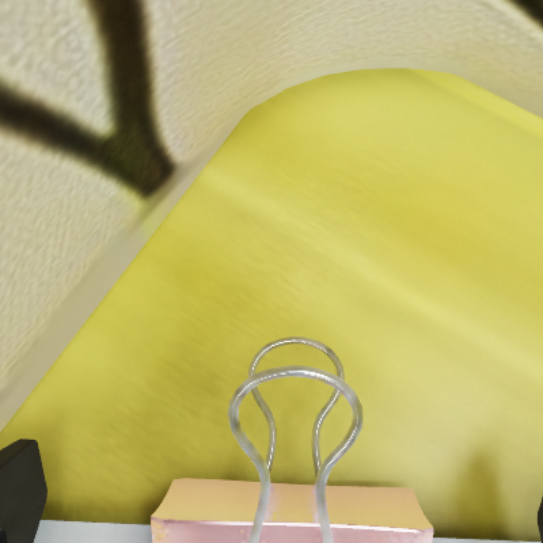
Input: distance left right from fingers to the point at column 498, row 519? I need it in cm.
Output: right 4.2 cm
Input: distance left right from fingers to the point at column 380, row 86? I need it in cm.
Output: right 2.1 cm
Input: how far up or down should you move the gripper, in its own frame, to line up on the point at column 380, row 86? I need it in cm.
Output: up 5.4 cm
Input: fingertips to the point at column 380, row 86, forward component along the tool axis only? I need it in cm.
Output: around 8.4 cm
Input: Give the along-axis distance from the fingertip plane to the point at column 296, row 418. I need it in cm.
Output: around 2.3 cm
